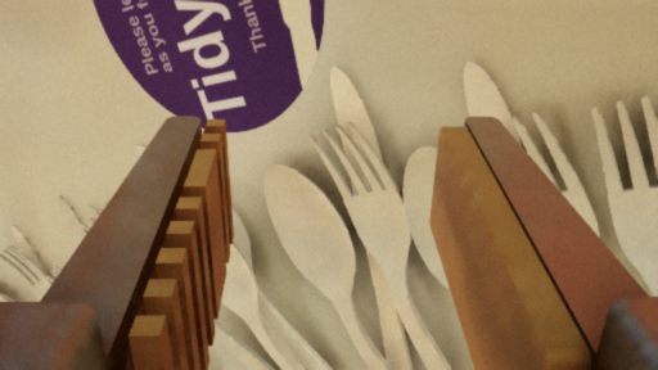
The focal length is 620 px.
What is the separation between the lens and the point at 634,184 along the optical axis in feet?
0.57

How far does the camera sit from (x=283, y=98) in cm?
23.3

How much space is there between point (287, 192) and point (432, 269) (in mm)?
65

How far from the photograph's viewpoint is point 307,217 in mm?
249

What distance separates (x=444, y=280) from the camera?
0.704 feet

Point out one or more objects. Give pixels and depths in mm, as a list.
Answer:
- beige fork [368, 219]: 229 mm
- beige spoon [327, 244]: 249 mm

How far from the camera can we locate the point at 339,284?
24.5 cm

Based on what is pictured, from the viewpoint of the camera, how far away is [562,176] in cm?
18.4

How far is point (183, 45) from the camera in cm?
24.9

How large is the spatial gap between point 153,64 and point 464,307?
228 mm

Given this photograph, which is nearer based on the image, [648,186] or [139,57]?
[648,186]

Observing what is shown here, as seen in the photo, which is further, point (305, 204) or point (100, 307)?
point (305, 204)

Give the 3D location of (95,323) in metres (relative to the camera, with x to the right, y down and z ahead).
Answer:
(-0.014, 0.008, 0.037)

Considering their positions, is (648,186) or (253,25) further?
(253,25)

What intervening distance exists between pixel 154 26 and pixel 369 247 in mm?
125

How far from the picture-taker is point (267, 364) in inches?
11.75

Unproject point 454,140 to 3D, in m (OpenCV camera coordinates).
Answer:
(0.014, -0.005, 0.070)
